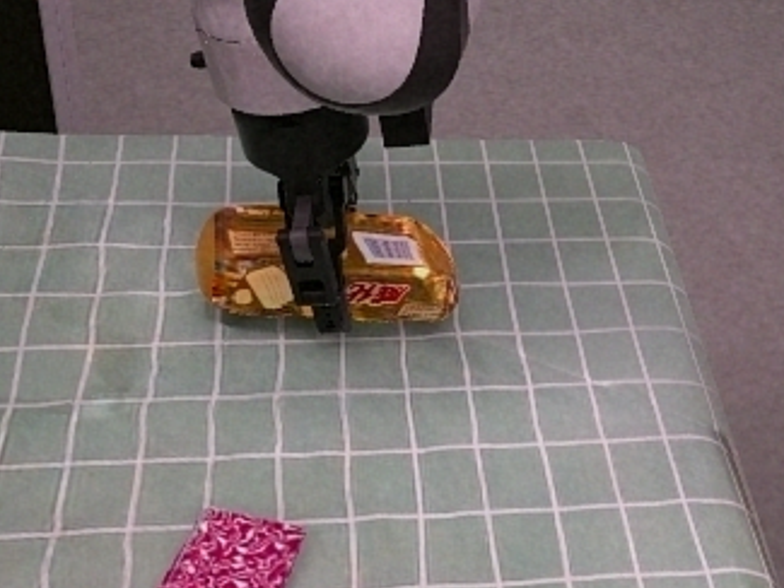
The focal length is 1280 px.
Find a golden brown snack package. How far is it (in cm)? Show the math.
Pixel: (408, 254)
Edges: (401, 216), (401, 320)
Size in pixels = 320 - 216 = 104 px
Actual size ≈ 6.8 cm
Depth = focal length × actual size / size in pixels = 1280 × 6.8 / 104 = 83.7 cm
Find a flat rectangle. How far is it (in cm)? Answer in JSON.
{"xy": [235, 572], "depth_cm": 65.8}
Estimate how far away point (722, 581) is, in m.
0.691
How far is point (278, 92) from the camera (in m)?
0.676
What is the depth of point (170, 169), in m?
0.928
